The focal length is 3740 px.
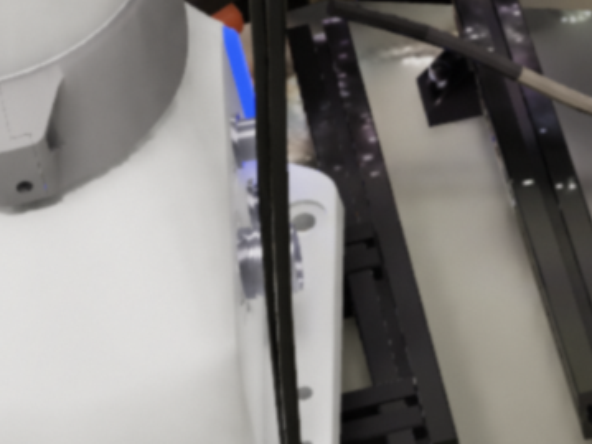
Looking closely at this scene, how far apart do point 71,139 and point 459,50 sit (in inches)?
6.30

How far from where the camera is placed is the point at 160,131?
45.62 inches

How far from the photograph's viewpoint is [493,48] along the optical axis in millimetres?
1319

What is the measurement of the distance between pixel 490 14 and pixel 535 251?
0.421 ft

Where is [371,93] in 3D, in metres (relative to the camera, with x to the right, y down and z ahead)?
(0.028, -0.047, 1.356)

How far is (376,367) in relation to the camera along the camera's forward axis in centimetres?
122.8

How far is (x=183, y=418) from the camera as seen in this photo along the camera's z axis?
1145 mm

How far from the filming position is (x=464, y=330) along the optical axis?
1.27 metres

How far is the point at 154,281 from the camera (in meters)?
1.14

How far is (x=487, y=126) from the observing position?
4.335ft

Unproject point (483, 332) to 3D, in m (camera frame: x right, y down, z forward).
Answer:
(0.064, 0.037, 1.264)

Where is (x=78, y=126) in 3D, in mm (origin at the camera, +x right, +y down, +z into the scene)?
(-66, -29, 1136)

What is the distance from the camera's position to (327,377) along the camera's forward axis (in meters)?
1.20

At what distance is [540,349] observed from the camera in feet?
4.12
